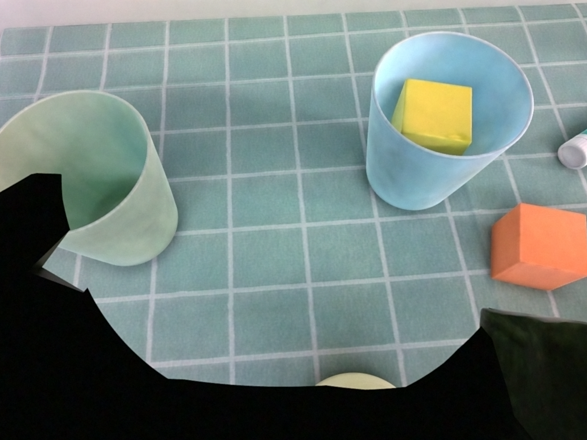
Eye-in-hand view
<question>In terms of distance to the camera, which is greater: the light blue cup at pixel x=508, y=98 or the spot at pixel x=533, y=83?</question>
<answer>The spot at pixel x=533, y=83 is the more distant one.</answer>
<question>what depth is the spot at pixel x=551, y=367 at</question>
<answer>About 74 mm from the camera.</answer>
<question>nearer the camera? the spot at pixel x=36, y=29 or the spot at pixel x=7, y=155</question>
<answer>The closer one is the spot at pixel x=7, y=155.</answer>
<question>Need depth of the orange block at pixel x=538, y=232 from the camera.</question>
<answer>The camera is 212 mm from the orange block at pixel x=538, y=232.</answer>
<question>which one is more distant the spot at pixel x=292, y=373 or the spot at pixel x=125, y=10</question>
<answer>That's the spot at pixel x=125, y=10.</answer>
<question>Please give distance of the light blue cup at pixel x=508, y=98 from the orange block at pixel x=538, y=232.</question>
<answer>Straight line: 73 mm.</answer>
